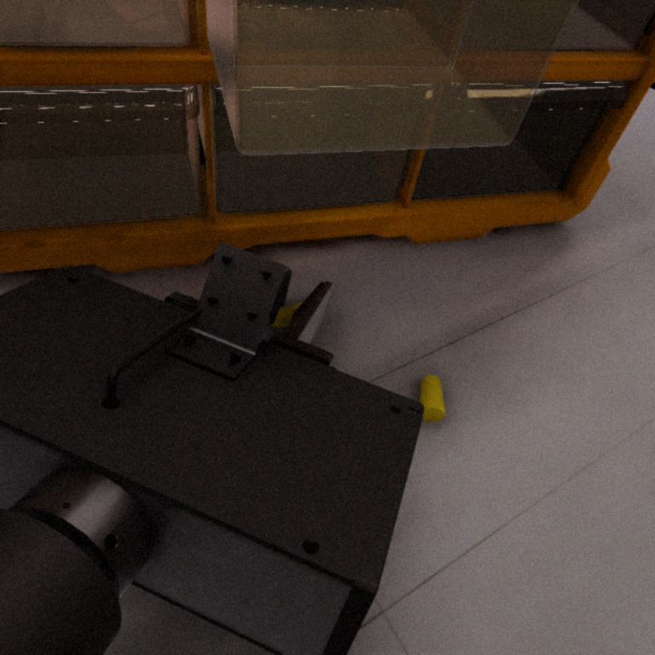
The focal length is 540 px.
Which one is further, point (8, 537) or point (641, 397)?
point (641, 397)

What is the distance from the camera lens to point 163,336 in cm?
18.1

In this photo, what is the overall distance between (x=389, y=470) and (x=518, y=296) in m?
0.209

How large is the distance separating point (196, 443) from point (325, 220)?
197mm

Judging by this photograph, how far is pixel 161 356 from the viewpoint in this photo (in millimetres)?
185

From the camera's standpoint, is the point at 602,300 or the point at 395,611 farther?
the point at 602,300

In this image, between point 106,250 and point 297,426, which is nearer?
point 297,426

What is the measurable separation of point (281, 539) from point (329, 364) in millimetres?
89

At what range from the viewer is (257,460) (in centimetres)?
15.5

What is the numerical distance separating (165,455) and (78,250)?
0.600 feet

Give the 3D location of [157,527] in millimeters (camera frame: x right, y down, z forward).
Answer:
(-46, 54, 145)

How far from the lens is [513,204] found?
356mm

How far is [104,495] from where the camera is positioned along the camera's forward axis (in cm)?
13.8

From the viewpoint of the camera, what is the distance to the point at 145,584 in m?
0.158

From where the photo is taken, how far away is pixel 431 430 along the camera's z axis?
266 millimetres

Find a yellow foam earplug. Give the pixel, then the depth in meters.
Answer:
(436,399), 0.264 meters

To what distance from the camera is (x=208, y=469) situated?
148mm

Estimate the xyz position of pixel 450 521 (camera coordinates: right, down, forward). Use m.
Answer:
(0.055, 0.086, 0.238)
